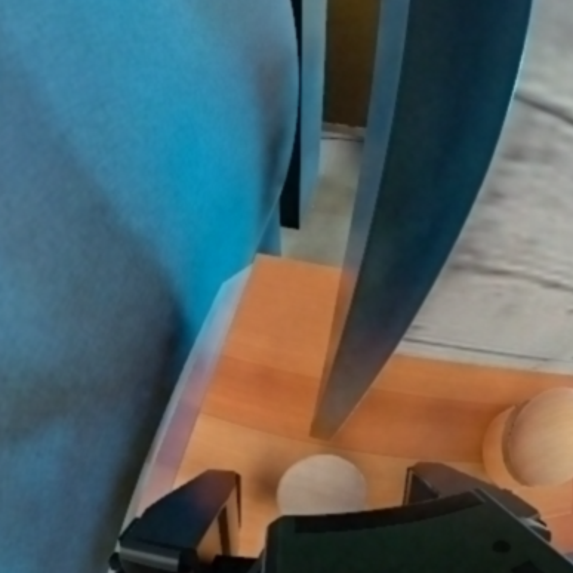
**depth from camera for the point at x=336, y=208
[cm] A rough figure will do. Tell me briefly.**
101 cm or so.

**From the camera's point of view, how much farther is the point at x=323, y=239 than the point at x=171, y=107 (cm)? A rough figure will do. Tell me briefly.**
By about 76 cm.

**quick check: the point at x=258, y=267 or the point at x=397, y=376 closer to cam? Tell me briefly.**
The point at x=397, y=376, I think.

**Are the camera and the point at x=133, y=184 separated by more than 7.6 cm?**
Yep

